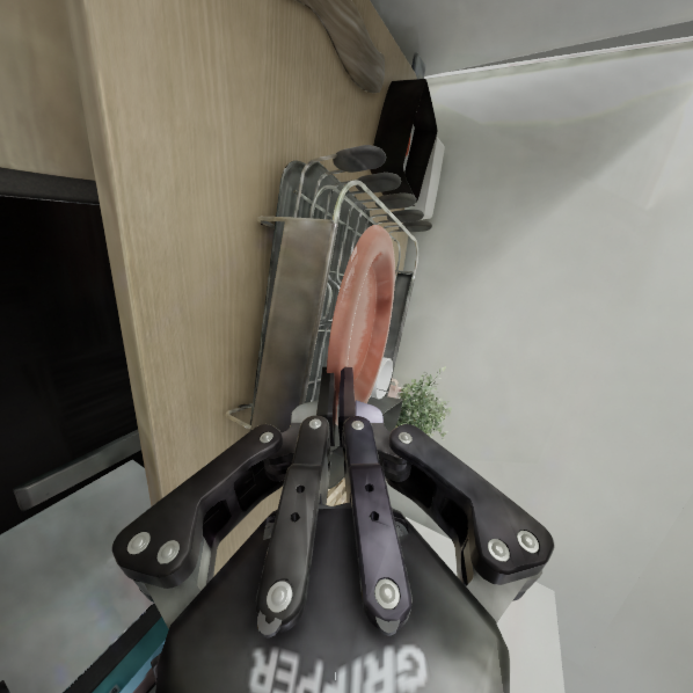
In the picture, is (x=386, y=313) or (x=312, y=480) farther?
(x=386, y=313)

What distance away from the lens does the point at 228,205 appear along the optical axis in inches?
12.84

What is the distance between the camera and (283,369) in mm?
337

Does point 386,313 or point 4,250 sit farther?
point 4,250

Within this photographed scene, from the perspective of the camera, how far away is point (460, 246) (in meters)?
0.821

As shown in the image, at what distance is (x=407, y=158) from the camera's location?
654mm

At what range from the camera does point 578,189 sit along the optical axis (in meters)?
0.675

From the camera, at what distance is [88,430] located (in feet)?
3.147

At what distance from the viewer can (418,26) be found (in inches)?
21.14

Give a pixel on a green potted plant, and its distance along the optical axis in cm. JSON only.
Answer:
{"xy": [422, 403], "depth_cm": 80.0}

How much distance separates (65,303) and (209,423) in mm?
780

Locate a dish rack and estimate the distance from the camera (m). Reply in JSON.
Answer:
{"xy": [315, 243], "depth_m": 0.310}

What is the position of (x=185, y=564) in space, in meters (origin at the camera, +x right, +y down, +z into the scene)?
(-0.044, 0.060, 0.084)

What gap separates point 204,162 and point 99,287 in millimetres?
840

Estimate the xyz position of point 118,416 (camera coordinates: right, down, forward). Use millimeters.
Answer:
(-776, 238, 1030)

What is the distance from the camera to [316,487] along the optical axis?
0.097m

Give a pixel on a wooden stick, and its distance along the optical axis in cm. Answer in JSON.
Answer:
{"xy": [336, 24], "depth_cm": 39.1}

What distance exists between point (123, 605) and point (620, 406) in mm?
1249

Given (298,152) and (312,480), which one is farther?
(298,152)

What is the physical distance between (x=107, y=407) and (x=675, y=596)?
1.709 metres
